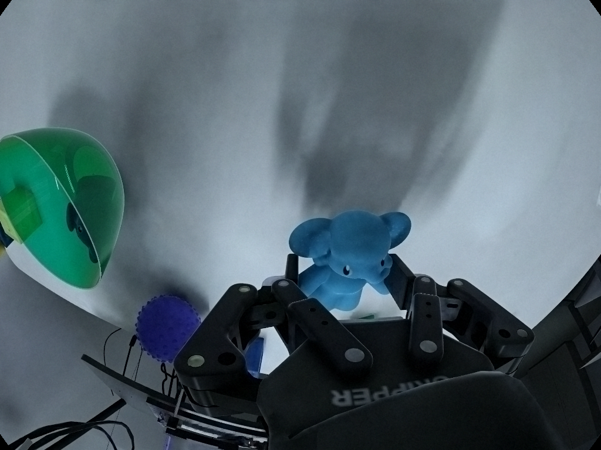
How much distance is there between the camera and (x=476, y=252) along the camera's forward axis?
0.697ft

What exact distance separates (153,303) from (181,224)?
10.9 centimetres

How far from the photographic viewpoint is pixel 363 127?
157 mm

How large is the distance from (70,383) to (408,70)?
1.316 meters

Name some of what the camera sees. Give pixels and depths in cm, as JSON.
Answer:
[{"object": "green bowl", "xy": [56, 163], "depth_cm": 9.9}, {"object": "light blue toy", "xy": [358, 234], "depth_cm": 13.2}]

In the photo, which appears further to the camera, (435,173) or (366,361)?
(435,173)

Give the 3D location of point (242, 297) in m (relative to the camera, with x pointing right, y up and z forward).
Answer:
(-0.025, -0.032, 0.105)

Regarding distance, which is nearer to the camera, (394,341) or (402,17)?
(394,341)

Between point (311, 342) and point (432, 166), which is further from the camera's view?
point (432, 166)

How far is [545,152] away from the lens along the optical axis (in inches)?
5.59

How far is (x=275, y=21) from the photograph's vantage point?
0.390ft

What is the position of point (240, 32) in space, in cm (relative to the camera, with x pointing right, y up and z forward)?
(-3.7, 12.1, 12.3)

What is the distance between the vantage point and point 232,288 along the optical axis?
112mm

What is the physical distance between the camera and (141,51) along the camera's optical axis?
0.416ft

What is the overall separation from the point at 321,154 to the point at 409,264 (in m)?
0.137

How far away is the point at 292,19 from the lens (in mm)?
118

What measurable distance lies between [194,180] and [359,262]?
0.141 m

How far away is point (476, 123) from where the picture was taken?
14.3cm
